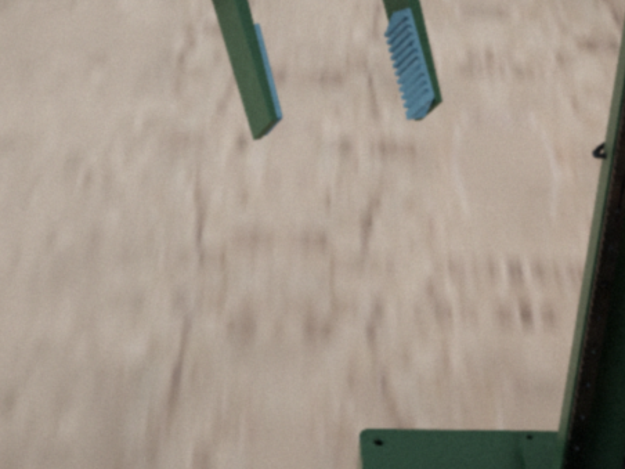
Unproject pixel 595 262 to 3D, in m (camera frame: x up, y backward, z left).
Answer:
(-0.025, -1.617, -0.257)

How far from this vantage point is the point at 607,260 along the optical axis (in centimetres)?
160.4

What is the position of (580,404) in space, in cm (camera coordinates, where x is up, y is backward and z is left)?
(-16.2, -170.2, -25.5)

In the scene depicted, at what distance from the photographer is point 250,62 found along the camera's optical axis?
78.4 cm

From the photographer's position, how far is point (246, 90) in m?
0.794

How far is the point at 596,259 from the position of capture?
161.5 cm

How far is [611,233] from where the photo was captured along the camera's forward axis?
1586mm

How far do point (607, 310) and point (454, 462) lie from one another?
0.335 m

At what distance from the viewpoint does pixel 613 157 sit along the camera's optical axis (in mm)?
1552

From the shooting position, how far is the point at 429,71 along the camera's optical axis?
0.813m

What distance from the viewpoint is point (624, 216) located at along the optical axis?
1576 mm

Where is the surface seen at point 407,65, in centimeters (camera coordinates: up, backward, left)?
(7.8, -82.2, -4.4)

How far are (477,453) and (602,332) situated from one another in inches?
12.24

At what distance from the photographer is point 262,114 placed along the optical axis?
78.3cm
